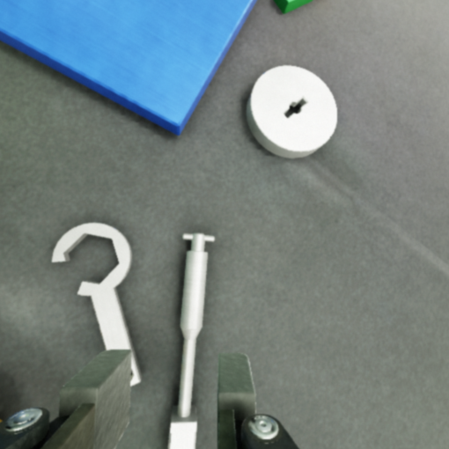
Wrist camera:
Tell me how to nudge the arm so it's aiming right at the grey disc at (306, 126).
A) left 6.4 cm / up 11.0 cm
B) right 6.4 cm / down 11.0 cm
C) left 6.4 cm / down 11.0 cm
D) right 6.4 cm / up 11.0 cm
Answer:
D
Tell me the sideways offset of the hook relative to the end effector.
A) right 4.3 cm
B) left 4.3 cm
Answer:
B
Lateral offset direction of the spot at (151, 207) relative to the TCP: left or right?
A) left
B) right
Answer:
A
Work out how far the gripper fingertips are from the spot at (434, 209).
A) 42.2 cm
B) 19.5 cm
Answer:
B
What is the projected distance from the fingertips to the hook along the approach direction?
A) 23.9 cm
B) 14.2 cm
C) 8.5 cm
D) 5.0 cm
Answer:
D
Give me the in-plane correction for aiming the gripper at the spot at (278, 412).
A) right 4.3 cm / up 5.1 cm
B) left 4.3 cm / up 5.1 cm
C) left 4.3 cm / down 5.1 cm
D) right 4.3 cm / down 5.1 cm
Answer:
D
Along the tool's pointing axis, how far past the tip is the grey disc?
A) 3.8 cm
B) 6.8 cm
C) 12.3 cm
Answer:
B
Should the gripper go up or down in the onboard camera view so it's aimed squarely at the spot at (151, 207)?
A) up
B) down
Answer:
A
